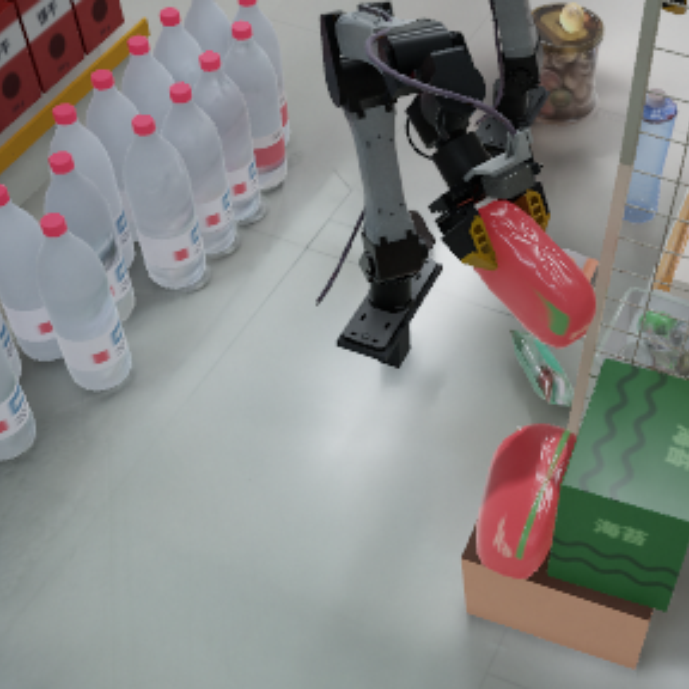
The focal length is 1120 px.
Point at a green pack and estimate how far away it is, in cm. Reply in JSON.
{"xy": [656, 427], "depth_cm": 131.1}
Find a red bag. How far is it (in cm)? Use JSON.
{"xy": [541, 309], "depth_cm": 120.1}
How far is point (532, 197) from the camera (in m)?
1.25
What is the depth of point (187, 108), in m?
1.74
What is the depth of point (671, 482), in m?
1.26
